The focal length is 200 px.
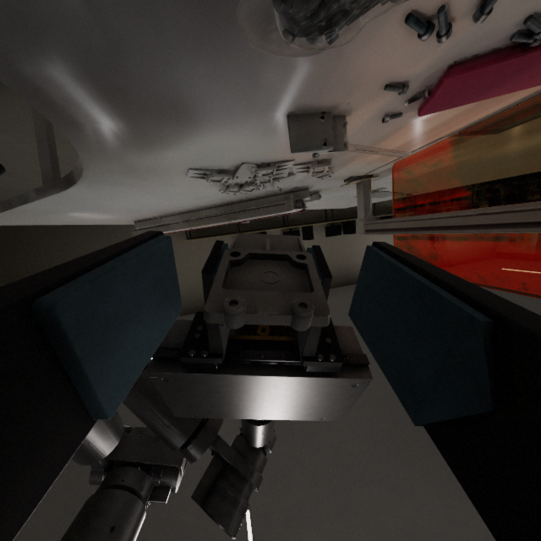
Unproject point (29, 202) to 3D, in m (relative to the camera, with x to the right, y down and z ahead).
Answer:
(-0.586, -0.165, 0.477)

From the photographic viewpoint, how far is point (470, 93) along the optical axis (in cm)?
23.4

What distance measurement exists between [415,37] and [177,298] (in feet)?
0.899

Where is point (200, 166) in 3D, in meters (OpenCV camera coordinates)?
(-0.138, -0.205, 0.389)

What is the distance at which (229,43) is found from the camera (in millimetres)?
149

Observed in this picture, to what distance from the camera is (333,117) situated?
265 mm

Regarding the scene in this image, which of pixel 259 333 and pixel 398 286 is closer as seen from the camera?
pixel 398 286

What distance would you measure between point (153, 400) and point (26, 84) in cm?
30.9

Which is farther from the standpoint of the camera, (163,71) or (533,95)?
(533,95)

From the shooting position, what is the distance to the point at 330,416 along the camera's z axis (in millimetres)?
174

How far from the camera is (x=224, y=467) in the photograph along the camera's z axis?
0.773ft

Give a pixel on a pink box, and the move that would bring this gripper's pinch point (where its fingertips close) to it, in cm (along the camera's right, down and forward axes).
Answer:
(473, 72), offset (20.6, -20.2, 12.8)

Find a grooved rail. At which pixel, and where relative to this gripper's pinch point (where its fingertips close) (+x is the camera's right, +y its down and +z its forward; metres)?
(222,207), offset (-0.195, -0.262, 0.738)

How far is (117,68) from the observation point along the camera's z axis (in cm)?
15.8

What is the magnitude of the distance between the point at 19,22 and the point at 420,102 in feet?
1.274

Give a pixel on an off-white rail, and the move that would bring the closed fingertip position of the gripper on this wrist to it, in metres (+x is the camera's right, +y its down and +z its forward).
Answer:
(237, 216), offset (-0.131, -0.220, 0.726)

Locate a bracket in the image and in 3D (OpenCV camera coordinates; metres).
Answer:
(333, 132), at (0.086, -0.188, 0.268)

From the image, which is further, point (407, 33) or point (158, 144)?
point (158, 144)

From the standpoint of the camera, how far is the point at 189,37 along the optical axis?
0.141 metres

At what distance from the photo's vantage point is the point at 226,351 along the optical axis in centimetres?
13.7

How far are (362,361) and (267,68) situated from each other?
0.257 metres
